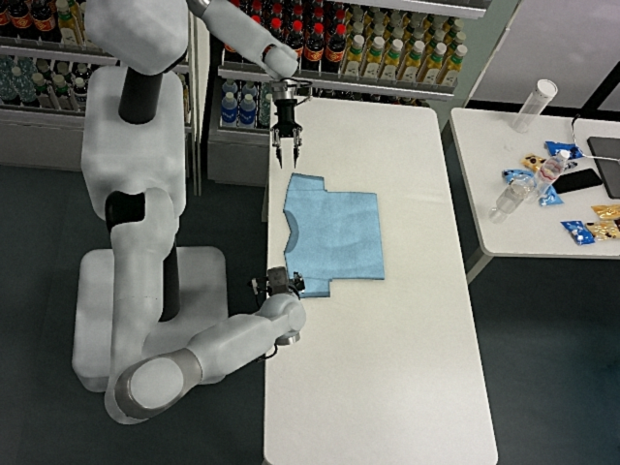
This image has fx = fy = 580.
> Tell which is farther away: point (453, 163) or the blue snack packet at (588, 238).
point (453, 163)
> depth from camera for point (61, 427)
2.02 metres
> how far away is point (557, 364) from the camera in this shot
2.43 metres
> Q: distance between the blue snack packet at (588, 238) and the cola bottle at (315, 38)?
1.11 metres
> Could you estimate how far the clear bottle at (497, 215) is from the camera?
1.77 metres
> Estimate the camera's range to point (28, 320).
2.20 metres
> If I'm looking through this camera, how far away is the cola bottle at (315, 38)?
1.96 metres
